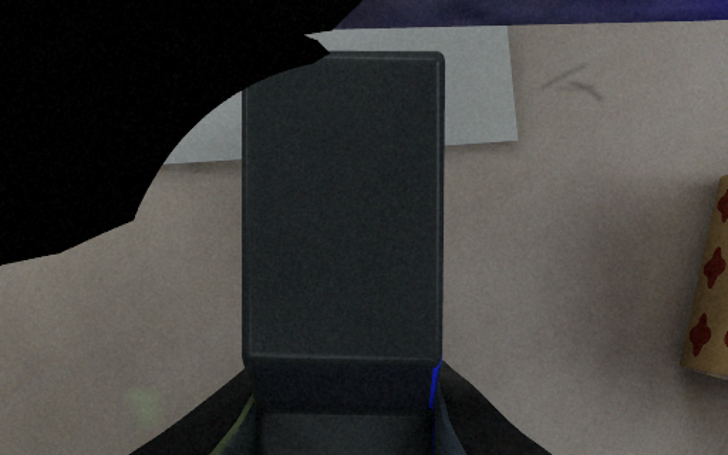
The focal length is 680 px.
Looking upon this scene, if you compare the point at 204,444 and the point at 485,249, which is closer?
the point at 204,444

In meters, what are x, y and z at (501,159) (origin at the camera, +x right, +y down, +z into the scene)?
(0.040, -0.020, 0.199)

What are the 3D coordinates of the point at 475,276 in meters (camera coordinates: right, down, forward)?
(0.032, 0.014, 0.195)

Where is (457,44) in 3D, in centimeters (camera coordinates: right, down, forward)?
(2.7, -5.3, 19.9)

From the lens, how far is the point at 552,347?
0.632 ft

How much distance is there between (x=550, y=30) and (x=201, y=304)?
0.13m

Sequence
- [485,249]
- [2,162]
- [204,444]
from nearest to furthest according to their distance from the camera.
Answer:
[2,162]
[204,444]
[485,249]

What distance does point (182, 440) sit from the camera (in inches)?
3.65

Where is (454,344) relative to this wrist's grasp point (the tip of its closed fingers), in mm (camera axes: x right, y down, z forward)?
(28, 5, 67)

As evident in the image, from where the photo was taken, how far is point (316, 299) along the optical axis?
9.4 centimetres

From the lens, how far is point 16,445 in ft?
0.62

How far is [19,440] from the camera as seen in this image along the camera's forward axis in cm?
19.0

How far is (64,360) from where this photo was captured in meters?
0.19

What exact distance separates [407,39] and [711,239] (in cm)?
10.3

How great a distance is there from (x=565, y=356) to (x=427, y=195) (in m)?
0.12

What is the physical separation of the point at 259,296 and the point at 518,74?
0.14 metres

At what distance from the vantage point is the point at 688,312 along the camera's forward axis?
19.4cm

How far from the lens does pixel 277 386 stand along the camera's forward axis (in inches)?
3.91

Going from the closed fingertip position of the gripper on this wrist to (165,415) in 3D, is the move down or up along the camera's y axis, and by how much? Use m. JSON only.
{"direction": "down", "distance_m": 0.024}

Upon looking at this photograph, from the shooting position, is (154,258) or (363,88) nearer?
(363,88)

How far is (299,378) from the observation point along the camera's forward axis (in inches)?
3.84

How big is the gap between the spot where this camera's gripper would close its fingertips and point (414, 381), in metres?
0.03

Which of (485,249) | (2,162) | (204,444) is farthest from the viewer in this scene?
(485,249)

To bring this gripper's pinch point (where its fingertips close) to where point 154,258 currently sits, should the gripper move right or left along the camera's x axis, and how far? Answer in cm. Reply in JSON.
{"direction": "left", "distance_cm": 5.7}

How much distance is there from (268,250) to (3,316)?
0.14 meters

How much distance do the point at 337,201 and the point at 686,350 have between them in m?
0.14
